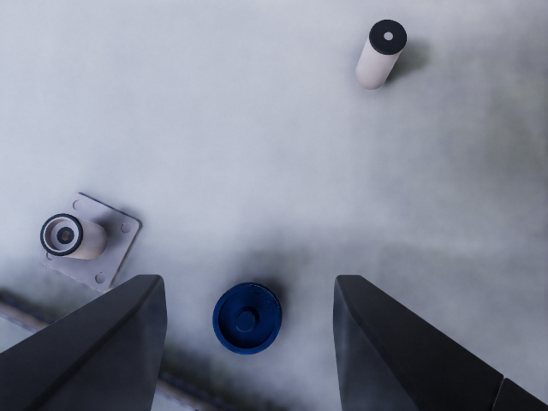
- Give the vertical distance between the gripper's pointing direction and the point at <237, 14> in the hand-mounted camera view. Use a full sentence.
- From the hand camera's perspective, the point at <237, 14> is offset from the gripper centerline by 46 mm up.
- how far left-right is the point at <237, 14> relative to the hand
Use a full sentence.
- Measured sideways from the fingers, the position of the point at <237, 14> is 5 mm left.
- Distance and direction, both horizontal and vertical, from the gripper's aim to the point at <223, 7>? Use a full sentence.
- To point right at the point at <223, 7>, I need to shift 8 mm left and 47 mm up.
- How far must the end effector move forward until its tips are level with the blue stepped cylinder seen at <253, 303>? Use a full sentence.
- Along the gripper's pointing direction, the blue stepped cylinder seen at <253, 303> lies ahead of the fingertips by 12 mm.
- how far ahead of the gripper tips is the point at <223, 7> along its axis
Use a full sentence.
- Only counting the approach direction, the point at <223, 7> is forward of the fingertip plane by 59 mm.
